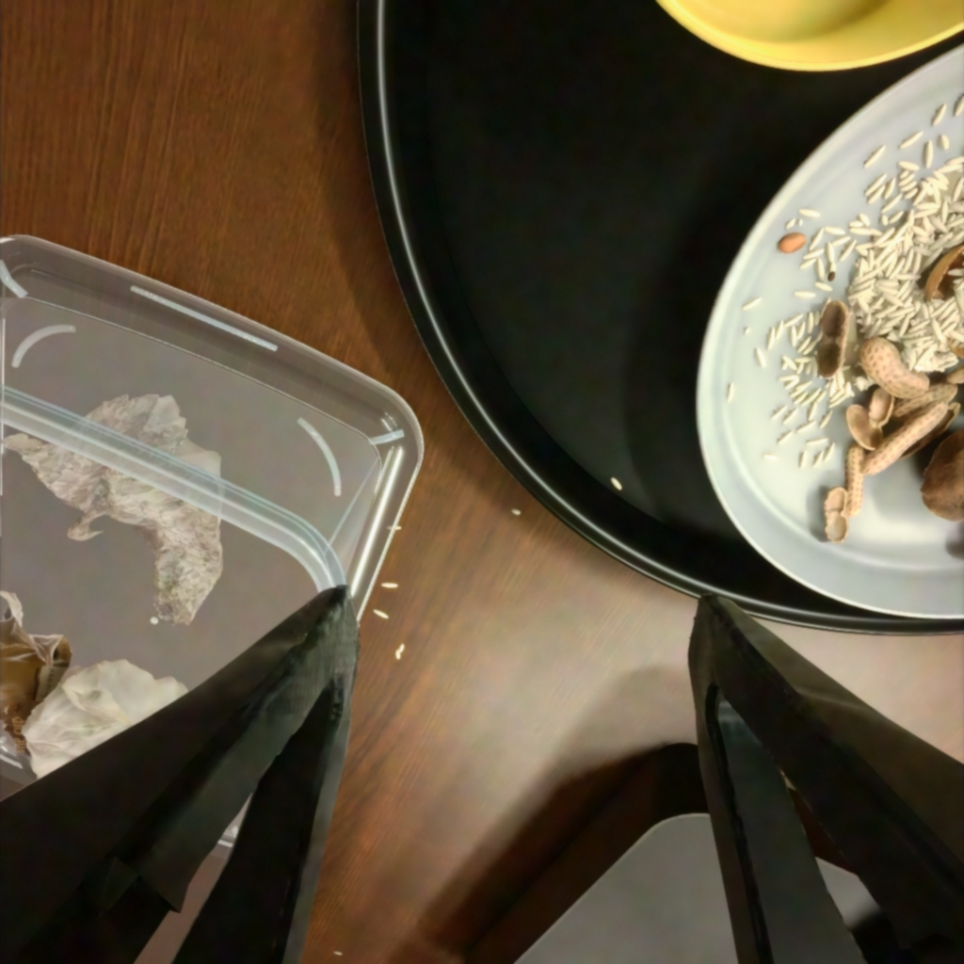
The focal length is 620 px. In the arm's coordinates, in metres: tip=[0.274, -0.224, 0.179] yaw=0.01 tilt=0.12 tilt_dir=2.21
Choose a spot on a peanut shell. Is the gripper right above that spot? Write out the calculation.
Peanut shell: at (902, 386)
Where the gripper would land: (548, 371)
Gap right in the picture ≈ 0.115 m
Gap up in the picture ≈ 0.002 m
Picture right, in the arm's axes = (cos(yaw), sin(yaw)) = (cos(0.01), sin(0.01)) = (1.000, 0.010)
Picture up, in the arm's axes = (-sin(yaw), cos(yaw)) = (-0.010, 1.000)
Move = gap right × picture right + gap up × picture up = 0.115 × (1.000, 0.010) + 0.002 × (-0.010, 1.000) = (0.115, 0.003) m
Target = tip + move = (0.274, -0.224) + (0.115, 0.003) = (0.389, -0.221) m
Distance to move = √(0.115² + 0.003²) = 0.115 m
Lined up (within 0.02 m)? 0.115 ≥ 0.02, so no
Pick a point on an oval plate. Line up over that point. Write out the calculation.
Oval plate: at (888, 562)
Where the gripper would land: (548, 371)
Gap right in the picture ≈ 0.133 m
Gap up in the picture ≈ -0.071 m
Picture right, in the arm's axes = (cos(yaw), sin(yaw)) = (cos(0.01), sin(0.01)) = (1.000, 0.010)
Picture up, in the arm's axes = (-sin(yaw), cos(yaw)) = (-0.010, 1.000)
Move = gap right × picture right + gap up × picture up = 0.133 × (1.000, 0.010) + (-0.071) × (-0.010, 1.000) = (0.134, -0.070) m
Target = tip + move = (0.274, -0.224) + (0.134, -0.070) = (0.408, -0.294) m
Distance to move = √(0.134² + (-0.070)²) = 0.151 m
Lined up already (within 0.02 m)? 0.151 ≥ 0.02, so no
